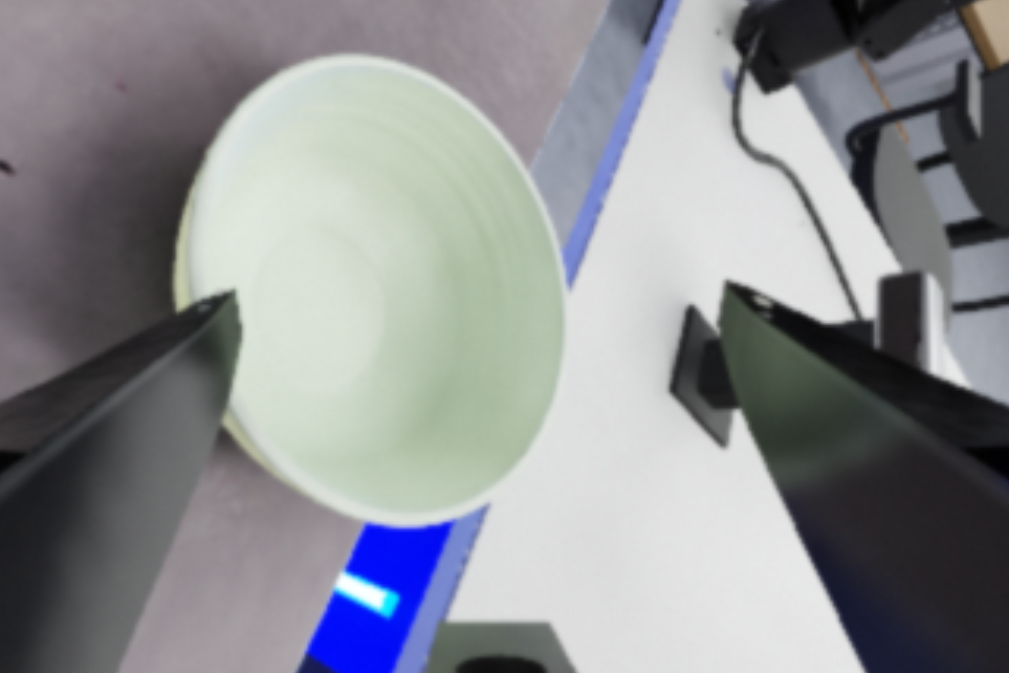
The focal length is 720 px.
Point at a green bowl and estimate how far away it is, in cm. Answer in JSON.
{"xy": [435, 404], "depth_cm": 25.0}
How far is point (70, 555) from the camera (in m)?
0.089
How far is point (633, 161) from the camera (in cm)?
41.2
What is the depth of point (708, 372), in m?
0.396
